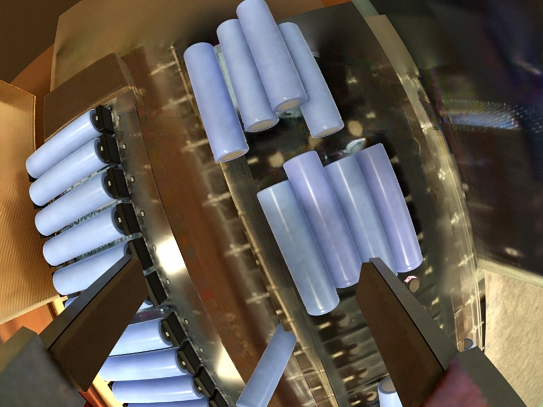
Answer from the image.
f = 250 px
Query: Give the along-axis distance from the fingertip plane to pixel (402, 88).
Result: 8.3 centimetres
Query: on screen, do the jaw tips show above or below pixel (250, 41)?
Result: below
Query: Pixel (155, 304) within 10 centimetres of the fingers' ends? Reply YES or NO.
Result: YES
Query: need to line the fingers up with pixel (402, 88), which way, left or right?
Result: right
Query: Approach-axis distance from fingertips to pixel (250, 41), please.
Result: 6.4 centimetres
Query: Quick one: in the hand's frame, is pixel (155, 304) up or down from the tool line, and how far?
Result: down by 3.6 centimetres
